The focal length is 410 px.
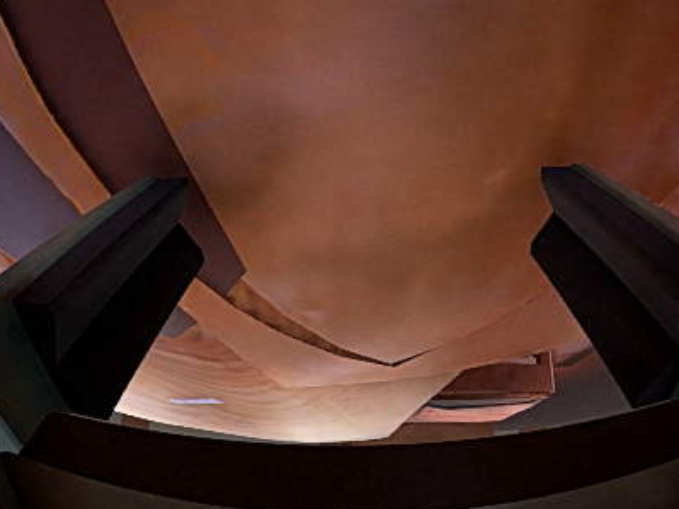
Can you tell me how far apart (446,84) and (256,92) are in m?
0.034

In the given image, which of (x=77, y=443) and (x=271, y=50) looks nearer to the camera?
(x=77, y=443)

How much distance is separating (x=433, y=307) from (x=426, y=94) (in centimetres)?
9.4

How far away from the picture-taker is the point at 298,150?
0.269ft

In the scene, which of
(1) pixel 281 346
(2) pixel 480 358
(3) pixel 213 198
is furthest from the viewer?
(2) pixel 480 358

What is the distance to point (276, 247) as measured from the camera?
11.4 cm

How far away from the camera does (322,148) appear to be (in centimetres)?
8.1

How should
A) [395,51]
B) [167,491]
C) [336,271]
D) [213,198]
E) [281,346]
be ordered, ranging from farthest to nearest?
[281,346] > [336,271] > [213,198] > [395,51] > [167,491]

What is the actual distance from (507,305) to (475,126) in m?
0.095

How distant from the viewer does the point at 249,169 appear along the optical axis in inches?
3.41

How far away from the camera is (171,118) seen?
7.4 centimetres

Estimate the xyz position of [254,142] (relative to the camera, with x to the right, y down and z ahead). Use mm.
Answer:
(-17, -23, 80)

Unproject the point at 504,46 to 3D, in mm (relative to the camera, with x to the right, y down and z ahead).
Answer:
(28, -35, 59)

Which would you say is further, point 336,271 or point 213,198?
point 336,271

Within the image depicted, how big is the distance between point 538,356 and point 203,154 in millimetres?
1476

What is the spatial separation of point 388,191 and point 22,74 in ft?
0.273

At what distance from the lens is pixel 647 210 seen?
0.054 metres

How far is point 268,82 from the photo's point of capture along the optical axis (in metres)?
0.067

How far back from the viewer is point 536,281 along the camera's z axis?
5.22 inches

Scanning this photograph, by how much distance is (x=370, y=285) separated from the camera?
5.19 inches

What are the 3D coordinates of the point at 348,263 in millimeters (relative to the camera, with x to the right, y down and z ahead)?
(2, 2, 120)

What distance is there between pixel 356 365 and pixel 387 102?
0.162 m

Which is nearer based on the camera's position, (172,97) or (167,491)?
(167,491)
